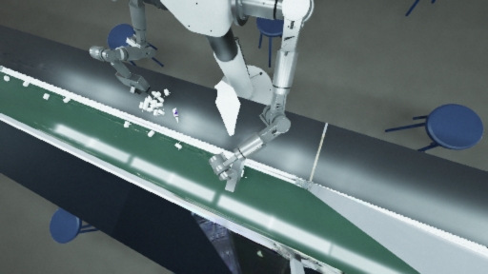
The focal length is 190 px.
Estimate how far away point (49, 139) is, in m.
1.406
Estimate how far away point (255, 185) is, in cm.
108.5
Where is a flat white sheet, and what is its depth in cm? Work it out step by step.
Location: (231, 111)
Endpoints: (219, 110), (239, 102)
Size in the image = √((239 - 219)² + (110 - 102)²) = 22 px
Physical size ≈ 13.6 cm
Distance from the camera = focal length × physical size / size in the image = 190 × 13.6 / 22 = 117.5 cm
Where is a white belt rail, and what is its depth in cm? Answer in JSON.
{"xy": [71, 96], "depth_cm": 143.3}
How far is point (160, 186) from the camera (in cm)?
118.8
